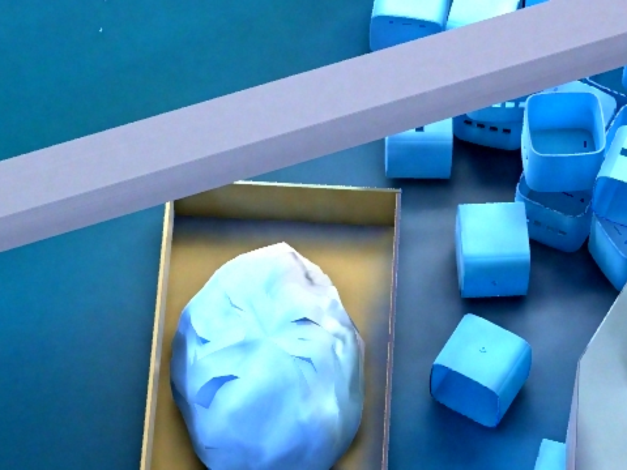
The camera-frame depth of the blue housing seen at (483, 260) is 3.2 metres.
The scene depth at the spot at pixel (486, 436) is 3.2 metres.
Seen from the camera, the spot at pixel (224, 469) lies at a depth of 3.1 metres.
